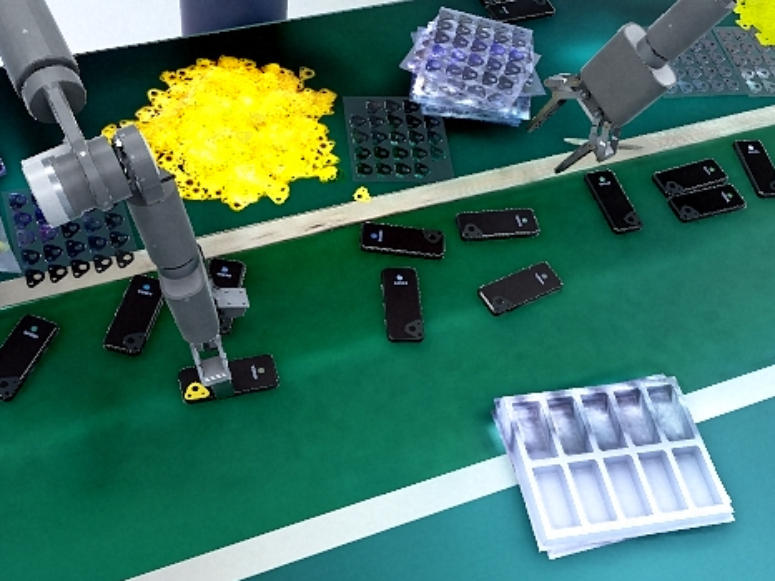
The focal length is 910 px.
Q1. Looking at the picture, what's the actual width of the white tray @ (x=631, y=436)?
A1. Side to side, the width of the white tray @ (x=631, y=436) is about 22.9 cm.

